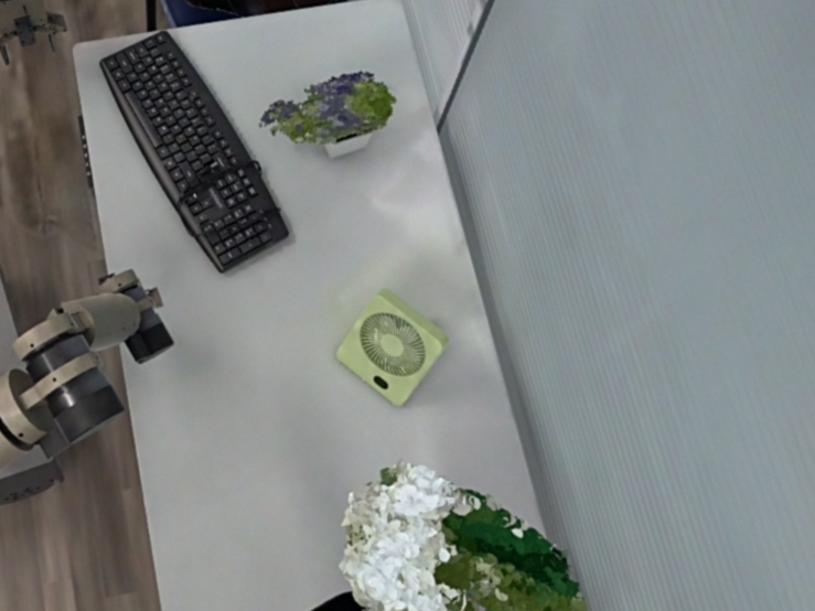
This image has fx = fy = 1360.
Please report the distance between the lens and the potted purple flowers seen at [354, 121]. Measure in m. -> 2.24 metres.
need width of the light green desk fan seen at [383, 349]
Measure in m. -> 0.13 metres.
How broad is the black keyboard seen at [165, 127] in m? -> 0.16 metres.
